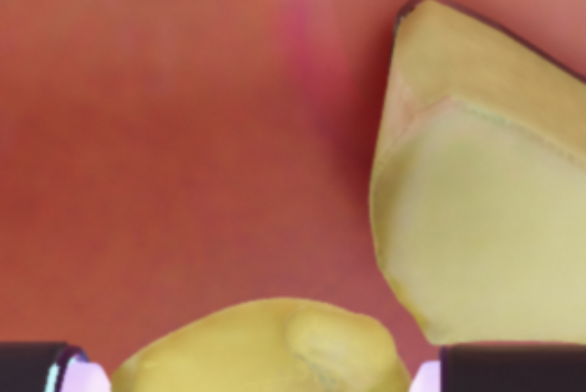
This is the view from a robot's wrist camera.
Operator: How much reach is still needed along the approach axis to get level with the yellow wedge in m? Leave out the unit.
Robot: 0.049
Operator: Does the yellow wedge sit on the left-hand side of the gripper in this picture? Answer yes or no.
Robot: no
